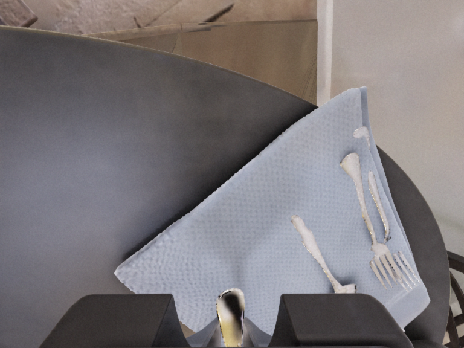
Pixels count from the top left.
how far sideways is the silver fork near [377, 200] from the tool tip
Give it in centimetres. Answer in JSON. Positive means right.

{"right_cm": 13.4}

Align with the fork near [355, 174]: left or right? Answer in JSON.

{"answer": "right"}

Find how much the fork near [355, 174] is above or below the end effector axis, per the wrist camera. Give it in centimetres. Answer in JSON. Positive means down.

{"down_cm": -7.1}

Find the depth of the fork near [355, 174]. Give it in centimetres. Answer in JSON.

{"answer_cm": 19.2}

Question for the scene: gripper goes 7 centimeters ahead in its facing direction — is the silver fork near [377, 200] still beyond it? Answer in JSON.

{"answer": true}

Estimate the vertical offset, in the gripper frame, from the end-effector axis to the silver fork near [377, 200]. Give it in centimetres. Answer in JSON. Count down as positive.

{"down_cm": -4.2}

